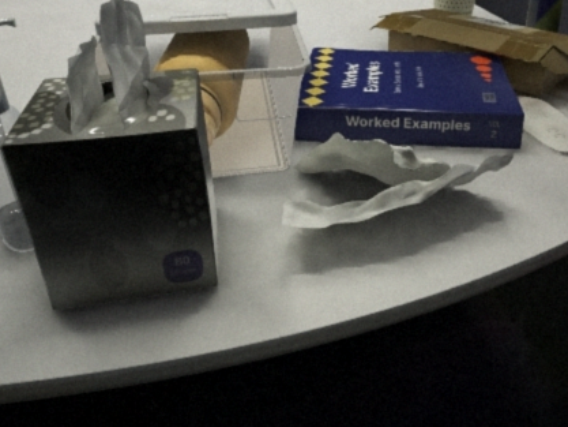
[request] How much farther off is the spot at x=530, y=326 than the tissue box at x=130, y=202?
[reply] about 0.951 meters
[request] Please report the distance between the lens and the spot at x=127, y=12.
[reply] about 0.404 meters
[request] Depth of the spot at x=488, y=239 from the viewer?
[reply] about 0.467 meters
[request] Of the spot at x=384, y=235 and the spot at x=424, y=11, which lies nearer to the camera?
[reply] the spot at x=384, y=235
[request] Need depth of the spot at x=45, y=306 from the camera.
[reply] about 0.439 meters
